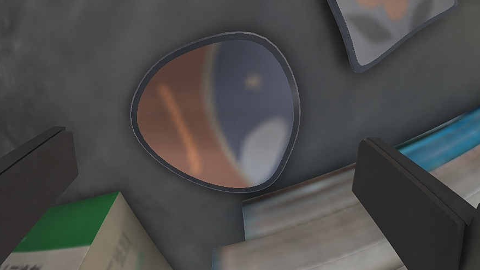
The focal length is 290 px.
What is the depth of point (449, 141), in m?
0.10
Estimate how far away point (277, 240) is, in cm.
9.5
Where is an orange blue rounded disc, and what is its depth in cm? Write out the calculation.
Pixel: (190, 113)
Endpoints: (143, 76), (296, 135)
Size in pixels = sqrt((296 - 143)^2 + (135 - 76)^2) = 164 px
True size: about 6.6 cm
Distance = focal length * true size / size in pixels = 290 * 6.6 / 164 = 11.7 cm
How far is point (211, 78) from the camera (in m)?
0.11
